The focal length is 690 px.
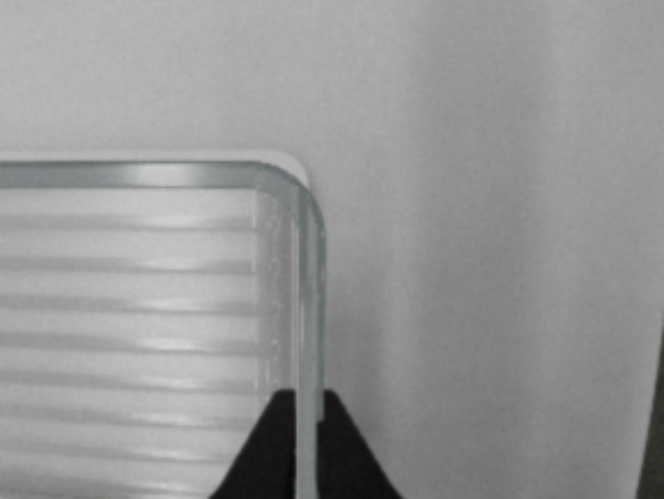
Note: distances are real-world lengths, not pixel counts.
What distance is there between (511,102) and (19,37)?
12.1 centimetres

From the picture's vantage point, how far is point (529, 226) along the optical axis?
0.166 metres

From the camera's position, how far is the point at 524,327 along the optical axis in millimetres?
171

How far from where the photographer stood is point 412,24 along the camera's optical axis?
15.6 centimetres

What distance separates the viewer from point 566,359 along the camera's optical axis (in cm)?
17.4

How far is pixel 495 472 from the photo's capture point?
0.179 m

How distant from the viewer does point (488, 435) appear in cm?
17.7

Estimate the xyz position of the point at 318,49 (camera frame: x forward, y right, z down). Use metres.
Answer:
(0.156, -0.003, -0.046)

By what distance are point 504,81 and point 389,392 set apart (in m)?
0.082

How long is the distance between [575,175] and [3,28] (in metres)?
0.147

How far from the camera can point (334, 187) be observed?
162 mm

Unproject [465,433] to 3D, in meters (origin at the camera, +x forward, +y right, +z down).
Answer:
(0.176, 0.035, 0.049)

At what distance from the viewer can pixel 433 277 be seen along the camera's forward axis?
16.8 cm

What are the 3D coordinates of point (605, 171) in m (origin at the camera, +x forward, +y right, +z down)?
(0.165, 0.069, -0.019)

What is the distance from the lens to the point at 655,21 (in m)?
0.158
